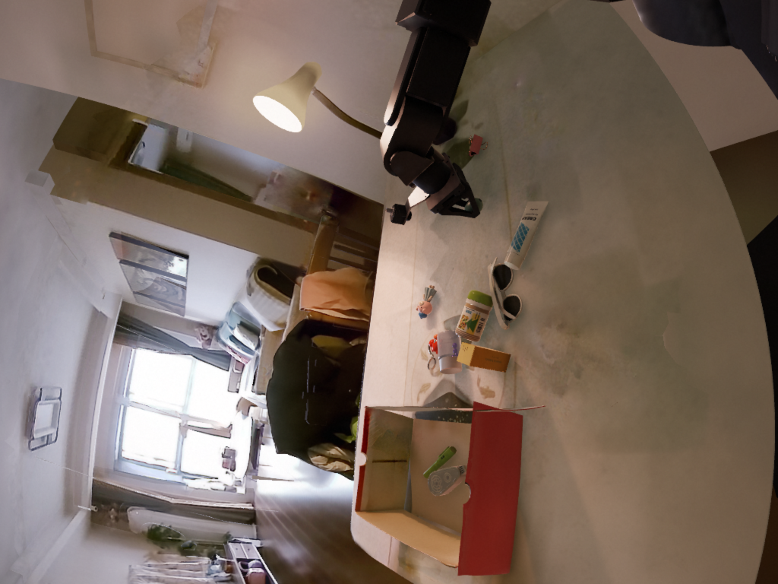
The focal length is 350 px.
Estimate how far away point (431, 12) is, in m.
0.346
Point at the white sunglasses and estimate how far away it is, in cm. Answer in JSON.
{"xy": [502, 274], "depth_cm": 55.5}
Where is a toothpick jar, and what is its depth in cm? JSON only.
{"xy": [475, 324], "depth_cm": 54.1}
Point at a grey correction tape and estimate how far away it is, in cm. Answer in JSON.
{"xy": [453, 479], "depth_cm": 47.6}
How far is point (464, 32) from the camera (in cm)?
37.0
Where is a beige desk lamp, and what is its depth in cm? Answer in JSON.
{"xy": [286, 115], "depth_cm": 73.4}
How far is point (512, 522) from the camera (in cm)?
38.9
